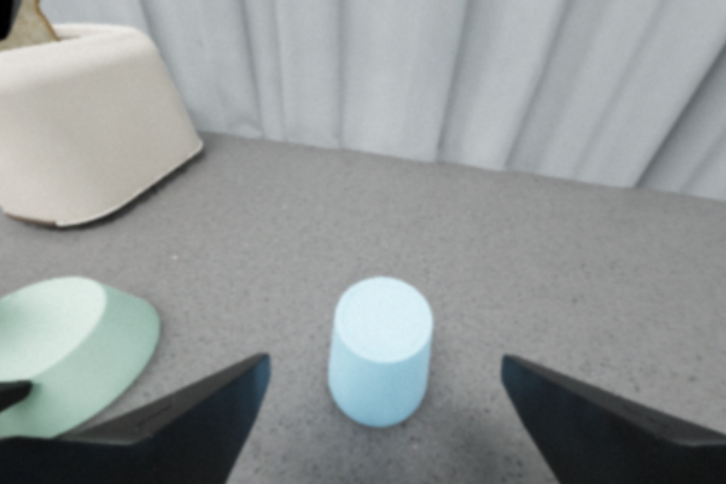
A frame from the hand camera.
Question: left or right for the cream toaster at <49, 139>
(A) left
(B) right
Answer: A

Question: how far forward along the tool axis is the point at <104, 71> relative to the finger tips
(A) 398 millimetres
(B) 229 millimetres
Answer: B

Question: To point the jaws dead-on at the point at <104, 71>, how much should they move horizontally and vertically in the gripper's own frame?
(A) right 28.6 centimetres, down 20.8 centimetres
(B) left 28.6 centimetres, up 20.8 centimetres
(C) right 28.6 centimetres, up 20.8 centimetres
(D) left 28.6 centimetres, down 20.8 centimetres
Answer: B

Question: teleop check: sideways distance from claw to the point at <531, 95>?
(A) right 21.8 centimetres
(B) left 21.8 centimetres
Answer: A

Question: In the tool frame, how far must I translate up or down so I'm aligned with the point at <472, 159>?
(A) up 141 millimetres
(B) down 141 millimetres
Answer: A

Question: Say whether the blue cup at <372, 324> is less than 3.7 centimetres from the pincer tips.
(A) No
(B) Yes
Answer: A

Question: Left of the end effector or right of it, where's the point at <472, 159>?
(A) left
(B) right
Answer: B

